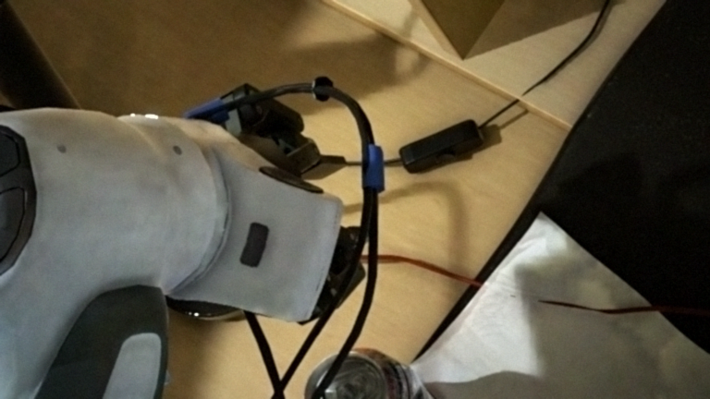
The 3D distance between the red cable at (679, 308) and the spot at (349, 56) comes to 32.4 cm.
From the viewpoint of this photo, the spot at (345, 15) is 114.9 cm away.
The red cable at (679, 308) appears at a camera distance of 95.9 cm.
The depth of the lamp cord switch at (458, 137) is 105.5 cm.
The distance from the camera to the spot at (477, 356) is 100.6 cm.
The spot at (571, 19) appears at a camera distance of 105.9 cm.
